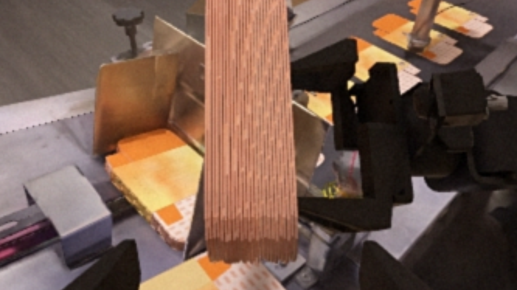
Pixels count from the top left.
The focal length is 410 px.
My hand camera: how far up or down to the point at (236, 82) from my aim? Tell me briefly.
Answer:
Approximately 4.0 centimeters up.
how much left or right till im lined up with the point at (236, 82)
Tell me briefly.
Answer:
Probably 0.4 centimeters to the left.
Tell me how much farther the gripper must advance to line up with the point at (236, 82). Tell me briefly.
Answer:
2.7 centimeters forward.
